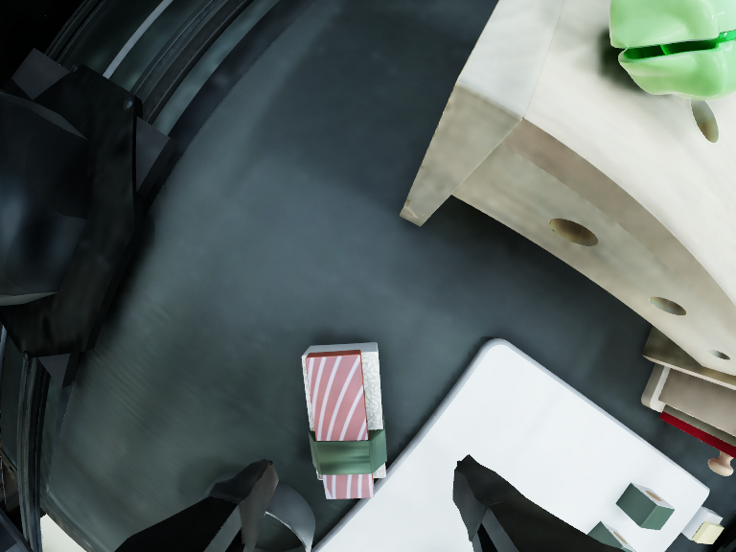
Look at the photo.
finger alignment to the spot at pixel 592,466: Right by 0.155 metres, down by 0.079 metres.
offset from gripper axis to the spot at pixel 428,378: Right by 0.036 metres, down by 0.013 metres.
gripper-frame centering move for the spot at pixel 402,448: Right by 0.023 metres, down by 0.054 metres.
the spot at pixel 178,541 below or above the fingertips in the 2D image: Below.
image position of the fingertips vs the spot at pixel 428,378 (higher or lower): Lower.
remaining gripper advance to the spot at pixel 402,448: 0.052 metres.
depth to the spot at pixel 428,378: 0.174 metres.
